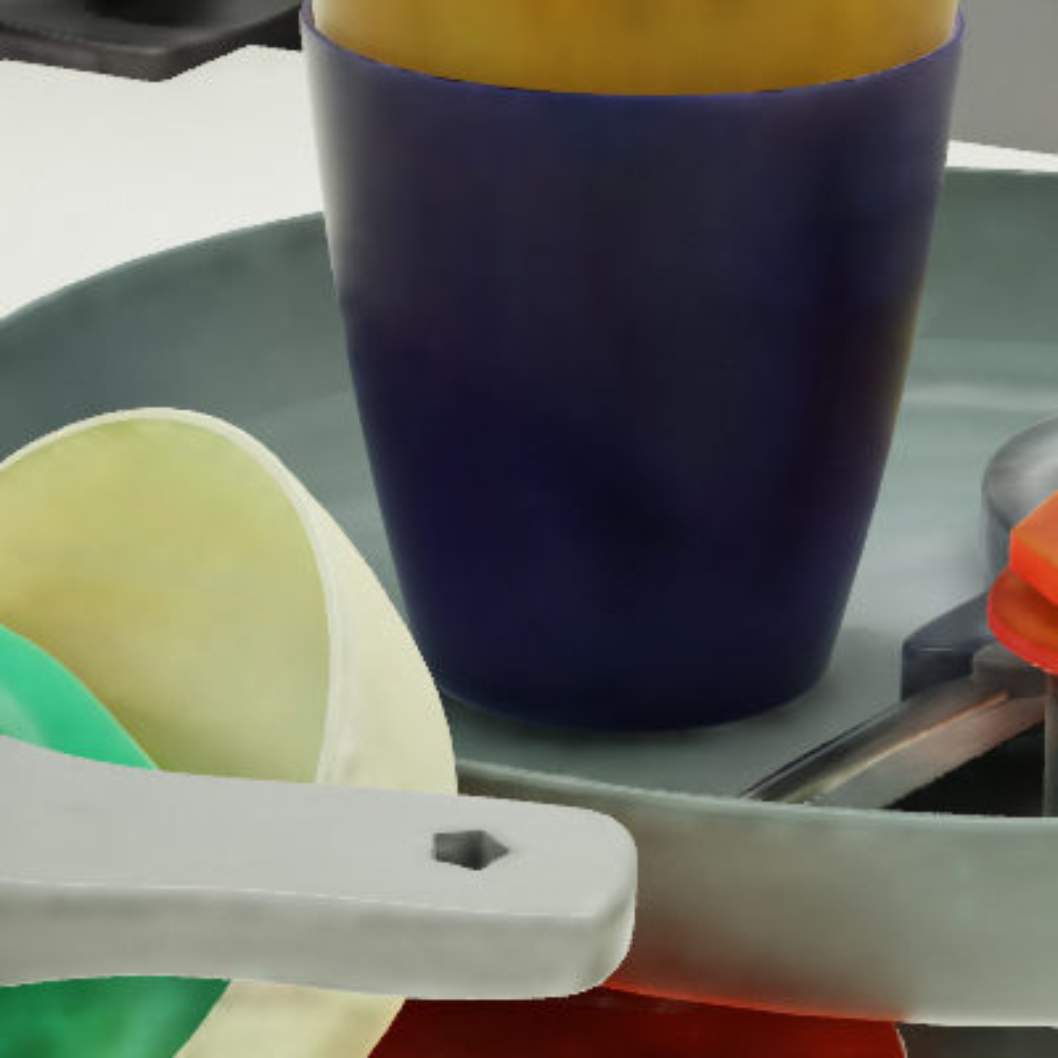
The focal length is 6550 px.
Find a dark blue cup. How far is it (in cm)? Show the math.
Position in the image: (723, 376)
Edges: (349, 365), (906, 371)
Size in the image = sqrt((906 - 349)^2 + (371 - 365)^2) = 557 px
Physical size: about 6.4 cm
Distance = focal length * physical size / size in the image = 6550 * 6.4 / 557 = 75.3 cm
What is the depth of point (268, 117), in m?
1.029
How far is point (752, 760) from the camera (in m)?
0.754
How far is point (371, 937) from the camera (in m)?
0.580
